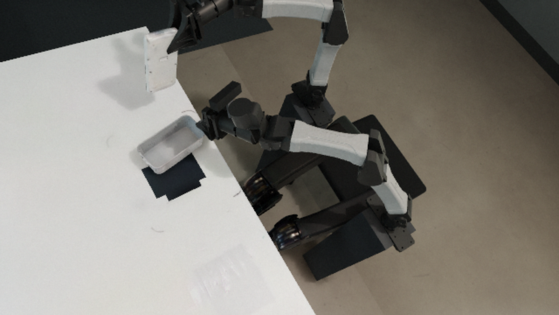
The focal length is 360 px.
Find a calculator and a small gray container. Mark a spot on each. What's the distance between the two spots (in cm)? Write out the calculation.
Calculator: at (155, 61), depth ≈ 91.0 cm
Small gray container: at (164, 149), depth ≈ 107.5 cm
Gap in the image plane ≈ 21.9 cm
Depth gap = 107.5 − 91.0 = 16.5 cm
Straight-line distance = √(gap in the image plane² + depth gap²) = √(21.9² + 16.5²) = 27.4 cm
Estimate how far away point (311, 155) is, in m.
1.410
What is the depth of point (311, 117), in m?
1.312
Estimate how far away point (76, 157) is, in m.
1.008
